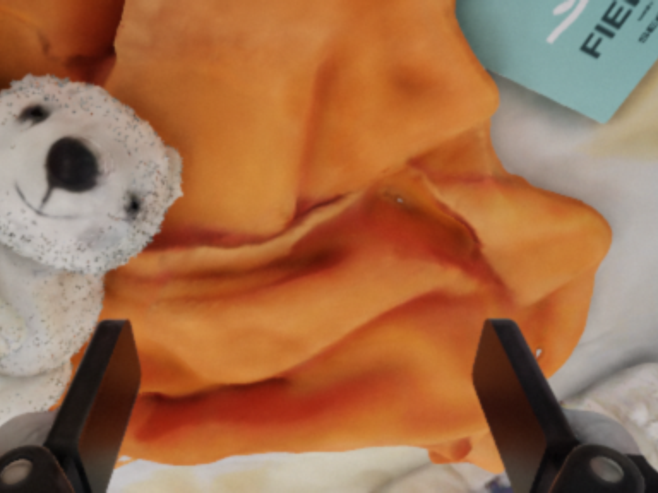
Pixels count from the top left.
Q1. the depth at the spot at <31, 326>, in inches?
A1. 7.7 inches.

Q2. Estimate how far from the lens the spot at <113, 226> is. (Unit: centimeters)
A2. 17.1 centimeters.

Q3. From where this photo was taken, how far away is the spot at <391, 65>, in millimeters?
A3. 241 millimeters.

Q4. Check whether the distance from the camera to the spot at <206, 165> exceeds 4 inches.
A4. Yep.

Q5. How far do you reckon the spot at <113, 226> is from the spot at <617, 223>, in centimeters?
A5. 32.7 centimeters.

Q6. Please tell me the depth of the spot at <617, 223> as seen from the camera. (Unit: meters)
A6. 0.372 meters.

